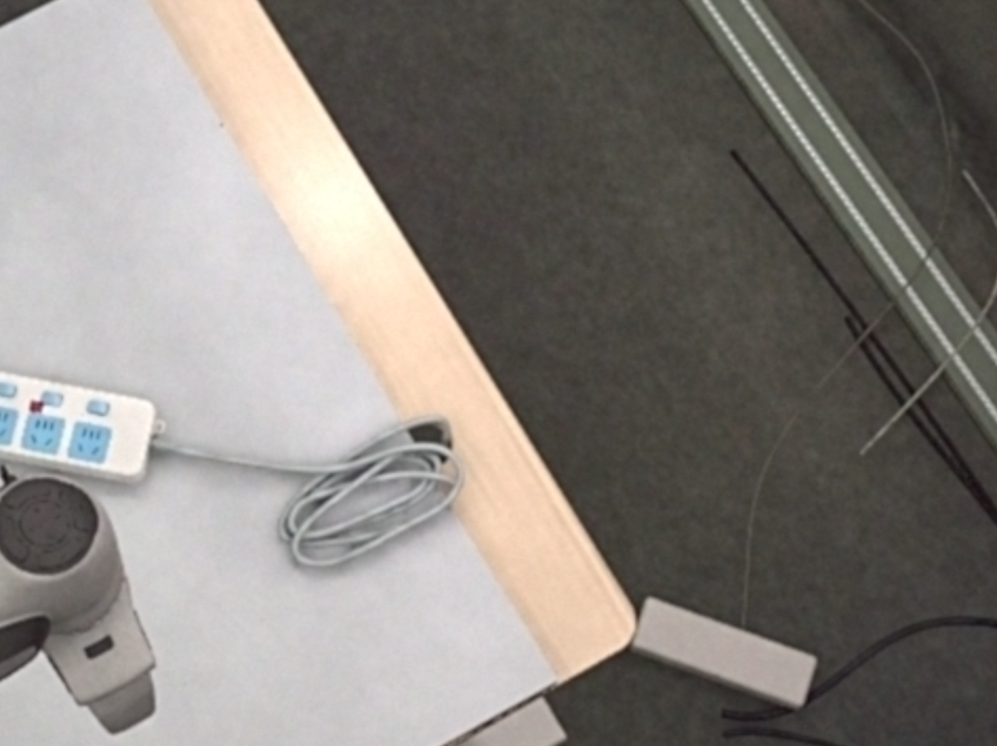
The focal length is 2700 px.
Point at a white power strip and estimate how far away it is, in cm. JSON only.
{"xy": [118, 450], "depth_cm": 239.7}
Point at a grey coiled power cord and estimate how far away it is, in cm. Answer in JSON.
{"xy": [293, 509], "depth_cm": 239.5}
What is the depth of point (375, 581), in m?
2.39
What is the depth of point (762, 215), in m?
3.21
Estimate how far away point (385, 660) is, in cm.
236.4
